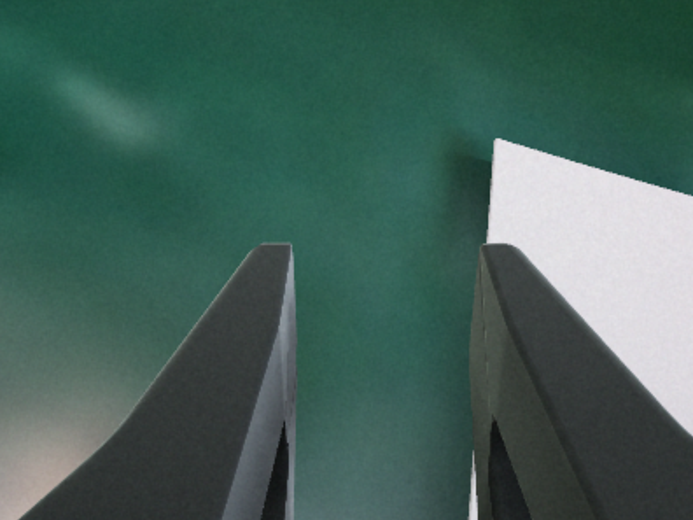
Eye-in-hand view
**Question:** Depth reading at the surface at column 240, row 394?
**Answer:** It's 0.066 meters away.

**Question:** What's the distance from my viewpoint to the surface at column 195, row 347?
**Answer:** Roughly 0.072 meters.

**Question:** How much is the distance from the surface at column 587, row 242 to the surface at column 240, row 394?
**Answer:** Roughly 0.132 meters.

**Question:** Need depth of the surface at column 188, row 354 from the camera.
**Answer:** Its depth is about 0.071 meters.

